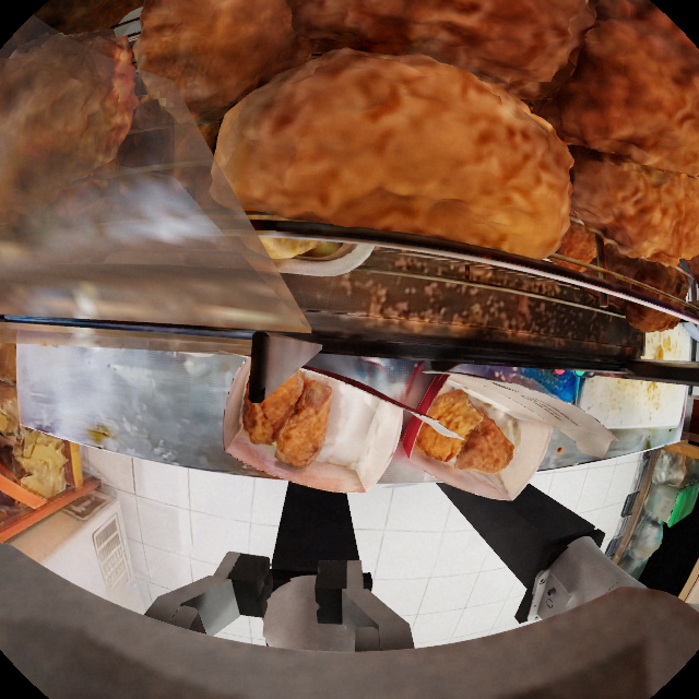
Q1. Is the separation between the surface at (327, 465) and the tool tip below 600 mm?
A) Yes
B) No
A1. A

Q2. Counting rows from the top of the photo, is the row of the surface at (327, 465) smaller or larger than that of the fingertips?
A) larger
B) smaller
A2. B

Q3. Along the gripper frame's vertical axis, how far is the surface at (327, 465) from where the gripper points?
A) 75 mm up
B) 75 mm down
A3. B

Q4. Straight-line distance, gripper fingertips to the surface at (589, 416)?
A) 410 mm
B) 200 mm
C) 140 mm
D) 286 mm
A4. D

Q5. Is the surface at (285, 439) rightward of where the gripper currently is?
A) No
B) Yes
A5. A

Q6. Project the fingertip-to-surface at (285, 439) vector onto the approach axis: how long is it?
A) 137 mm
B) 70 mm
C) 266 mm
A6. C

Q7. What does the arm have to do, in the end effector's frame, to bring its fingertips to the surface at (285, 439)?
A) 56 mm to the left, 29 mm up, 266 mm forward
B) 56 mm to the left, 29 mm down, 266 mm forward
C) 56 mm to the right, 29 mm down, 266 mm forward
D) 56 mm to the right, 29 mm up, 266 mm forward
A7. B

